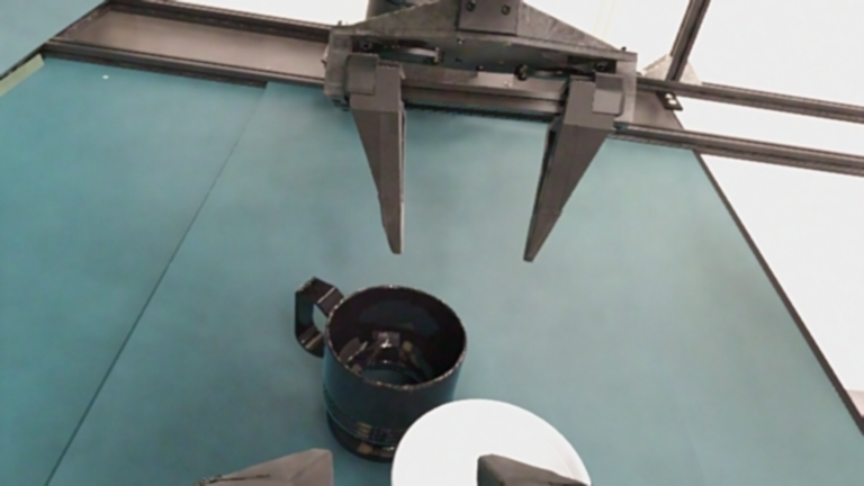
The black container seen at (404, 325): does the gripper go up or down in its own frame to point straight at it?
Down.
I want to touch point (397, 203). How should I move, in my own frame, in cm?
Left by 1.3 centimetres / up by 0.4 centimetres / forward by 21.6 centimetres.
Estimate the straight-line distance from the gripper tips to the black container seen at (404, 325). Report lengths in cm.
26.1 centimetres.
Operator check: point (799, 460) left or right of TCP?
Right.
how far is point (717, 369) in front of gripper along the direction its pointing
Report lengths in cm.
30.1 centimetres.
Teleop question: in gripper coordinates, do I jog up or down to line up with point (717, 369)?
Down.
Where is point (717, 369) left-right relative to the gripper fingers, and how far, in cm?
Right by 20.0 centimetres.
